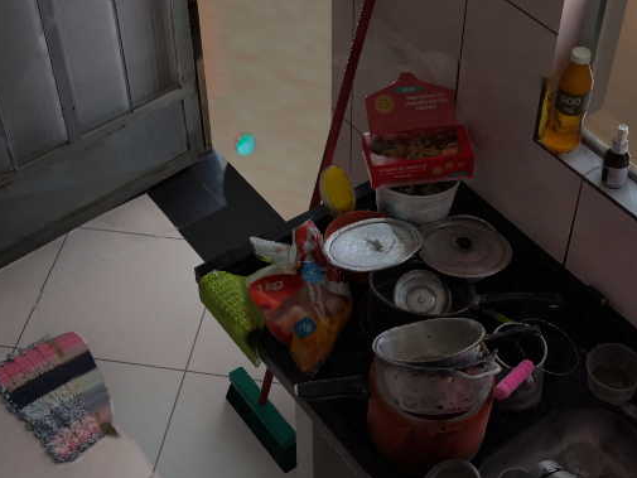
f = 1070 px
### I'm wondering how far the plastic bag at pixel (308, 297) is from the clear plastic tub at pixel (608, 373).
~0.57 meters

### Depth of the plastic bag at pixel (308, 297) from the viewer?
Its depth is about 1.98 meters.

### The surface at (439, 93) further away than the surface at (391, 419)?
yep

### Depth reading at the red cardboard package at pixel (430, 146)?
Looks like 2.09 meters.

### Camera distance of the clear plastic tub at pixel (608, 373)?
The camera is 1.95 meters from the clear plastic tub at pixel (608, 373).

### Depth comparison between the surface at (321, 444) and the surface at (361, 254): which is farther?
That's the surface at (321, 444).

